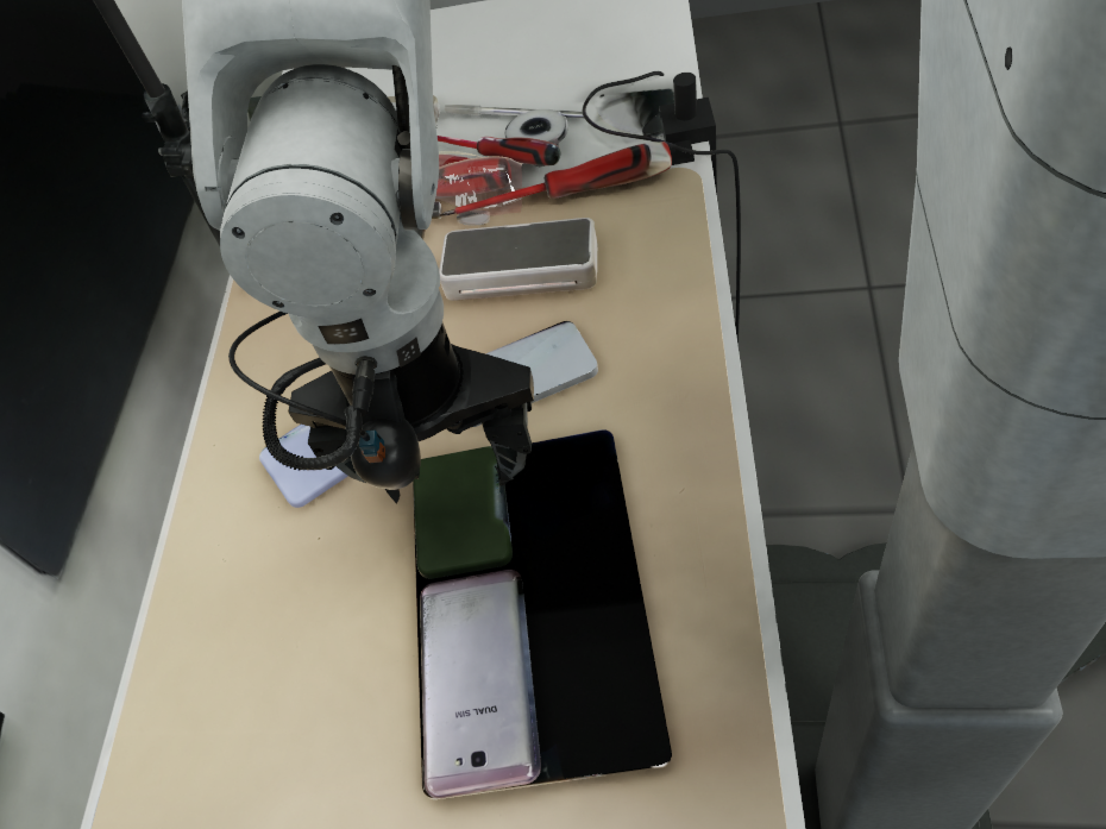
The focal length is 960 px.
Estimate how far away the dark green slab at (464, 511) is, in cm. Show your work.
True span ≈ 6.6 cm
Edge pixels: (415, 517), (507, 507)
Apparent span = √((507 - 415)² + (517 - 507)²) = 93 px
Depth = focal length · true span / apparent span = 960 · 6.6 / 93 = 68.1 cm
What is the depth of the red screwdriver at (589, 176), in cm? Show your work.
True span ≈ 19.5 cm
Edge pixels: (457, 214), (670, 153)
Apparent span = √((670 - 457)² + (214 - 153)²) = 222 px
Depth = focal length · true span / apparent span = 960 · 19.5 / 222 = 84.3 cm
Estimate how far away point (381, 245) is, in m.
0.416
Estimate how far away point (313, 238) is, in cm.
40.9
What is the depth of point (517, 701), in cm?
58.9
